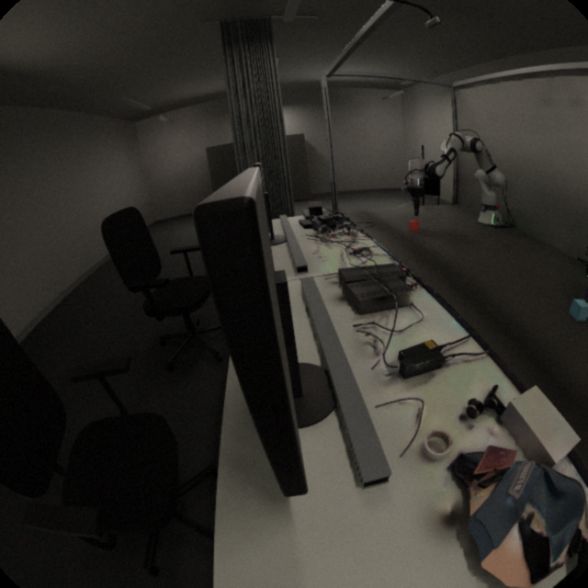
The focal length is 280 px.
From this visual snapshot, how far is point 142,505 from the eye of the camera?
21.80 inches

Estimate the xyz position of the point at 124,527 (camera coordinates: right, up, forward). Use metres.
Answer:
(-0.481, -0.663, 0.478)

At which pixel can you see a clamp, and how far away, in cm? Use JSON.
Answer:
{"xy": [479, 407], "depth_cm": 45.5}

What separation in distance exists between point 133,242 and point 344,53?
182.4 centimetres

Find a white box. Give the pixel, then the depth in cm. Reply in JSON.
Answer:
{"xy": [549, 446], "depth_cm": 29.4}

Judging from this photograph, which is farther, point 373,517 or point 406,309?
point 406,309

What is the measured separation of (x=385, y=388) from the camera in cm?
59.4

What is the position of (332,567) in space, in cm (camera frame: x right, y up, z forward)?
(5.8, -41.4, 27.1)

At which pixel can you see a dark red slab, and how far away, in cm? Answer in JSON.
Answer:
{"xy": [498, 458], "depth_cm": 34.8}

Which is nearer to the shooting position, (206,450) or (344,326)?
(344,326)

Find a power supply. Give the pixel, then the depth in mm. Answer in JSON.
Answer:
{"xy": [366, 291], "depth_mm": 881}

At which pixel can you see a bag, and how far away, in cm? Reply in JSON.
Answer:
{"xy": [503, 503], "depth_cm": 25.2}

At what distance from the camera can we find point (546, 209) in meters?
1.211

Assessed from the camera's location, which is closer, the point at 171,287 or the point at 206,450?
the point at 206,450

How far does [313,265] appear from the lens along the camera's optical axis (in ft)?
4.127

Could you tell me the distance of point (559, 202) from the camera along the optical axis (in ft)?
3.568

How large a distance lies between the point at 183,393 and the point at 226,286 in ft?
5.631

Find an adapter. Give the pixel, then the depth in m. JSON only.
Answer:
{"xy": [409, 367], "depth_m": 0.582}

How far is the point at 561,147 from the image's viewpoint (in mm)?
927

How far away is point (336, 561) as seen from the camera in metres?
0.278

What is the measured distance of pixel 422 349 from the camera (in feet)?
2.116

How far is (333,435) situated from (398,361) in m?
0.270

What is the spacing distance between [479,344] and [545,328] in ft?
0.916
